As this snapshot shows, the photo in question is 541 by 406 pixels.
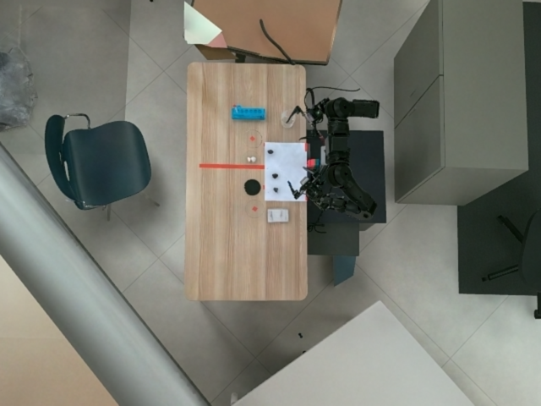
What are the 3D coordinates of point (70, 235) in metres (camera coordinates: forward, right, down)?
(4.410, -1.102, 0.179)

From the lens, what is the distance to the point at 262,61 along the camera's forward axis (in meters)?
4.880

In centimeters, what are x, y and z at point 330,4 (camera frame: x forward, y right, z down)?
(415.3, 31.4, -102.9)

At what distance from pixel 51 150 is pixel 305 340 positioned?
5.883 feet

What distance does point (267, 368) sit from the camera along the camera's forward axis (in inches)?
179.85

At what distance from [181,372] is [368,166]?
1.522m

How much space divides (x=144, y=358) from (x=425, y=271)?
2.136 meters

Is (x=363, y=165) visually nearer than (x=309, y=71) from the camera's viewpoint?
Yes

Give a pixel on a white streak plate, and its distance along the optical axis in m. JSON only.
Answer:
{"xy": [282, 216], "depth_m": 3.954}

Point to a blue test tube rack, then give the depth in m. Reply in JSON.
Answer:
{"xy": [245, 112], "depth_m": 3.965}

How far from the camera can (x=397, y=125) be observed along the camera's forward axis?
186.35 inches

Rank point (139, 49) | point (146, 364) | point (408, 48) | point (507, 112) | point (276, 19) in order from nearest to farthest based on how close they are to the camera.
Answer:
point (146, 364) → point (507, 112) → point (276, 19) → point (408, 48) → point (139, 49)

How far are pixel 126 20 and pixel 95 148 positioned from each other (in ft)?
3.321

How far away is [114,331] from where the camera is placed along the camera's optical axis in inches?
111.14

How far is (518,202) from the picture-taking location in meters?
4.827

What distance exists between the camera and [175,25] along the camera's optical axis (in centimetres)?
488.3

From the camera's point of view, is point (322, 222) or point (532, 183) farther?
point (532, 183)

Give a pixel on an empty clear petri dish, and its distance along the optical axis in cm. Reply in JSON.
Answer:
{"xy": [253, 206], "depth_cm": 396.0}

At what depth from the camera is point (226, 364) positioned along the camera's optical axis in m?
4.556

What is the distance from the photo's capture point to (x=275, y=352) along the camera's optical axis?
458.7cm
